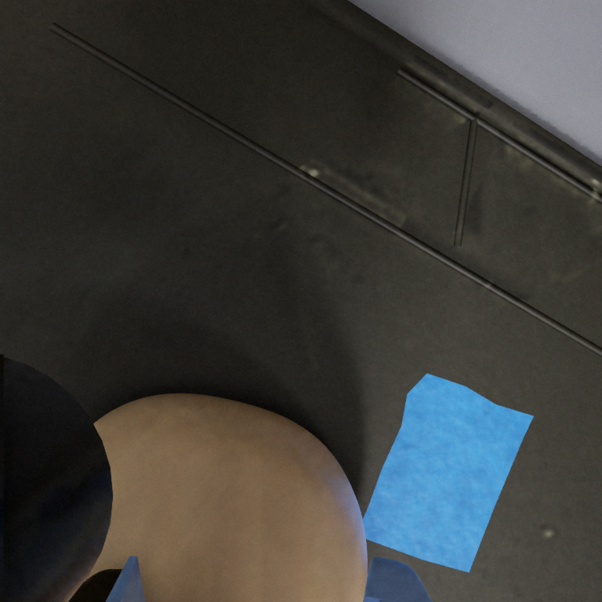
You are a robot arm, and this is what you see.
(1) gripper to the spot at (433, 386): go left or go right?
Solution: right
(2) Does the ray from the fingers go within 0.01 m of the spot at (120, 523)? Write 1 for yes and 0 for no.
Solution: 0
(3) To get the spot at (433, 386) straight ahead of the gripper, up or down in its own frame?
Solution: down
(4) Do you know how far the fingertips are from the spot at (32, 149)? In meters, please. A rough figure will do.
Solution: 0.12 m
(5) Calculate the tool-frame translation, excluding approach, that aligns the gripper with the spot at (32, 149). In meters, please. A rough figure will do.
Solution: left: 0.06 m, up: 0.04 m
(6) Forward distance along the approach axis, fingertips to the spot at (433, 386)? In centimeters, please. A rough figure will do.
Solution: 8 cm
